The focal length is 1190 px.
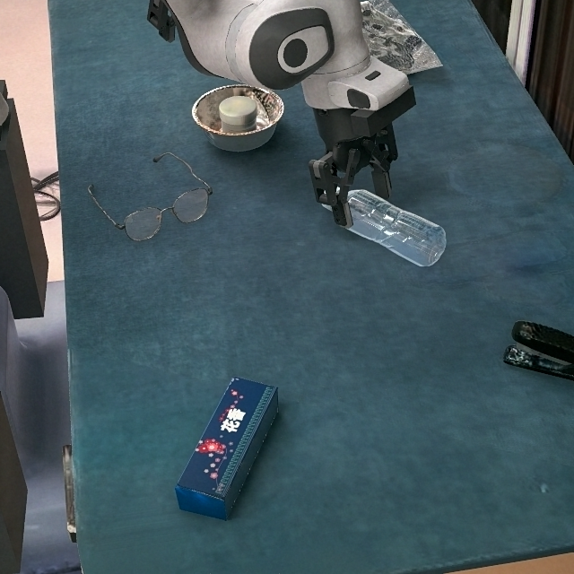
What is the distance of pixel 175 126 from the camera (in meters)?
1.756

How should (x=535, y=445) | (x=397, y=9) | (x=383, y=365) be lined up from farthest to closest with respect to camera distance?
(x=397, y=9) > (x=383, y=365) > (x=535, y=445)

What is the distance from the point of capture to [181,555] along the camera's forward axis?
1.183 meters

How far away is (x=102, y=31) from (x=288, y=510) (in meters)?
1.043

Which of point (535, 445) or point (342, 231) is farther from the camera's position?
point (342, 231)

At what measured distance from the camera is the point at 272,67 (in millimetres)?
1321

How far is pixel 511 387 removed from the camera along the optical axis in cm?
134.1

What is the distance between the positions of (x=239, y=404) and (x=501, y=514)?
0.297 metres

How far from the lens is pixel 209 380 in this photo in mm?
1363

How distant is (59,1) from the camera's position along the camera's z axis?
2059 mm

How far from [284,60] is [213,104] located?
1.426ft

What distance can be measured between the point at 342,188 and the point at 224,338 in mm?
241

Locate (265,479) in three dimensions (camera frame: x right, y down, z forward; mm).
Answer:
(-23, 202, 1252)

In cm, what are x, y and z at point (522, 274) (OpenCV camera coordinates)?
(29.3, -1.5, 148.3)

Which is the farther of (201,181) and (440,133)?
(440,133)

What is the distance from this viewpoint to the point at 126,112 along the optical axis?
178.9cm

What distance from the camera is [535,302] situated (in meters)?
1.444

